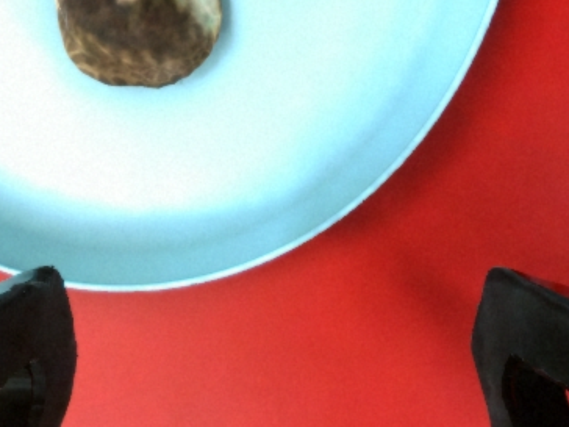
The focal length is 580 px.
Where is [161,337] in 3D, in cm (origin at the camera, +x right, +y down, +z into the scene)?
(-3.8, 3.8, 17.4)

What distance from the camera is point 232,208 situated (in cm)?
16.4

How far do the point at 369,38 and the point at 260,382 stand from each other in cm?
10.3

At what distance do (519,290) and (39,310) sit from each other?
0.191 feet

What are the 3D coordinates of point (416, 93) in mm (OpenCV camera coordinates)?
(32, -29, 151)

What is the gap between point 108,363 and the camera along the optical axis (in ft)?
0.573

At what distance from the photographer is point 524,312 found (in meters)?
0.071

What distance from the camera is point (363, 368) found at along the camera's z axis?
0.578 ft

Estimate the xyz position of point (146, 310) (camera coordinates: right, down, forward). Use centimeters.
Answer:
(-4.2, 2.9, 17.2)

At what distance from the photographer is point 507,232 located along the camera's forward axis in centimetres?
17.0

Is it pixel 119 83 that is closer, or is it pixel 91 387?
pixel 119 83

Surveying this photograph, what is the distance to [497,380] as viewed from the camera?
0.254ft

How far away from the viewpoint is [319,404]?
0.178 metres

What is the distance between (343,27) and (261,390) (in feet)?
0.350

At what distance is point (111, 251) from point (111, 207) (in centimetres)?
1.3

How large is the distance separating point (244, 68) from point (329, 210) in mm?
45

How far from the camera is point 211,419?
0.178 metres

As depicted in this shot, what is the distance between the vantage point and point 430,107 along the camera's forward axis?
0.470ft
